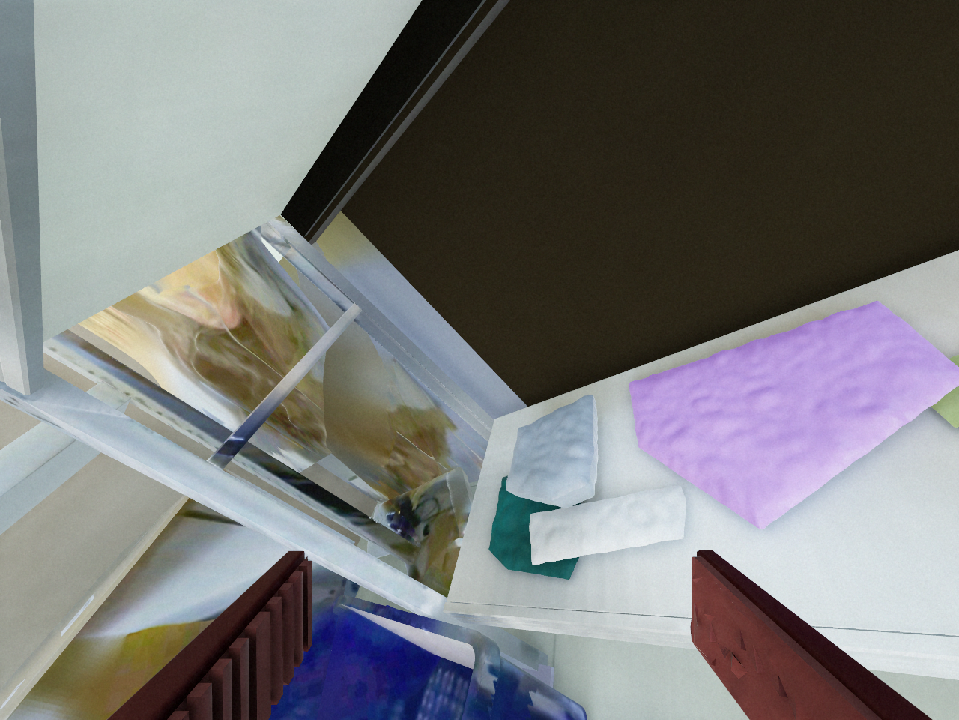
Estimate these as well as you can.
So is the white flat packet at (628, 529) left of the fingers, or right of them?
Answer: right
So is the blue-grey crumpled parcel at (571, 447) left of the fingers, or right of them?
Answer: right
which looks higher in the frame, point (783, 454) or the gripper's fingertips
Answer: Point (783, 454).
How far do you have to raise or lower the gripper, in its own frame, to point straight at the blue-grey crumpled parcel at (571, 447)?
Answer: 7.2 cm down.
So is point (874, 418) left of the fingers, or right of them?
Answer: right
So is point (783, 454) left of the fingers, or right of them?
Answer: right
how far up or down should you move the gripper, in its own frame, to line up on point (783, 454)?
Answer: 4.4 cm down.
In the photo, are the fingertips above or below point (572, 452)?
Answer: Below.
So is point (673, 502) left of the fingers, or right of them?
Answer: right
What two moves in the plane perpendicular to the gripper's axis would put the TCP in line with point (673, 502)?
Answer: 22.3 cm to the right / 11.5 cm down.
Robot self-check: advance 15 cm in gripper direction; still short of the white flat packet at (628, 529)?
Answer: Yep.
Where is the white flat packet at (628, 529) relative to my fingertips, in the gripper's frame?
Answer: 17.3 cm to the right / 14.8 cm down / 31.9 cm forward.
